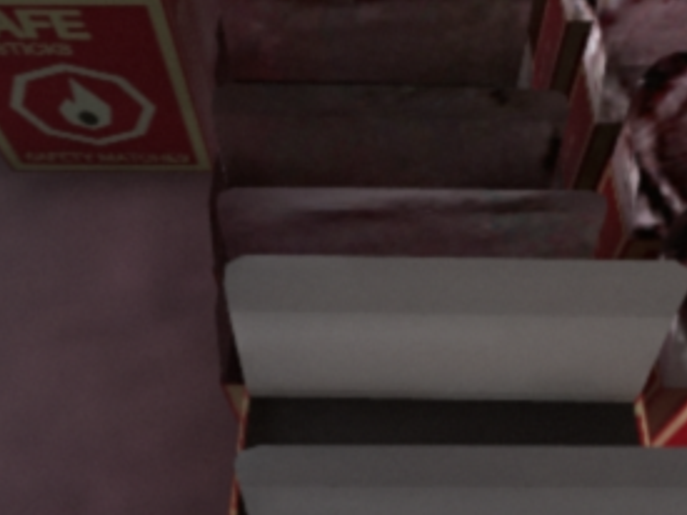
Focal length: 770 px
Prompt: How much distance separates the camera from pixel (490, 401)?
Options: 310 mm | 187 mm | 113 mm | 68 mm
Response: 113 mm

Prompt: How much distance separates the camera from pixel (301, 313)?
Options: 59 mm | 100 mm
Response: 100 mm

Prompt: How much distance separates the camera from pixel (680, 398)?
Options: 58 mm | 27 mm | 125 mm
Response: 125 mm

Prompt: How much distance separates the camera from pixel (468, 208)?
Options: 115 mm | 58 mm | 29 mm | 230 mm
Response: 115 mm

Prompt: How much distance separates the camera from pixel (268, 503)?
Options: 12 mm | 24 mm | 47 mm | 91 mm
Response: 91 mm

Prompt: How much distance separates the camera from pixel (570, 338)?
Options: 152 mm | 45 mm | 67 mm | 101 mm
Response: 101 mm

